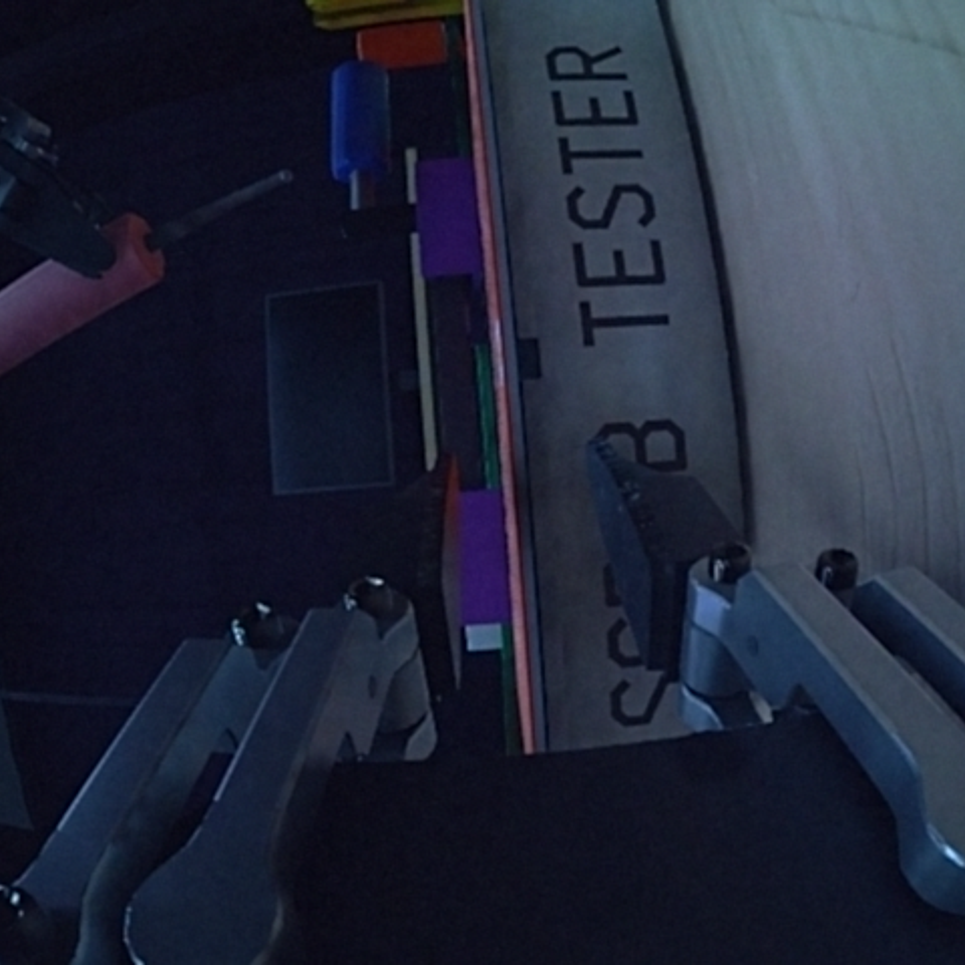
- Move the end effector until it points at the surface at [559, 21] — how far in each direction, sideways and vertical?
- Move 15 millimeters right and 112 millimeters up to align with the surface at [559, 21].
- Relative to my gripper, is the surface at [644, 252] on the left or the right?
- Looks like right.
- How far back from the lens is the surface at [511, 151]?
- It's 157 millimeters away.
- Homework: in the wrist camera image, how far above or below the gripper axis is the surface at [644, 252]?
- The surface at [644, 252] is 44 millimeters up.
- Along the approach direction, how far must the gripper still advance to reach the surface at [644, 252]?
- 35 millimeters forward.
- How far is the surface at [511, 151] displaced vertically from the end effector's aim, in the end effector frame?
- The surface at [511, 151] is 70 millimeters up.
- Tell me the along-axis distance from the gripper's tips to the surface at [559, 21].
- It's 66 millimeters.
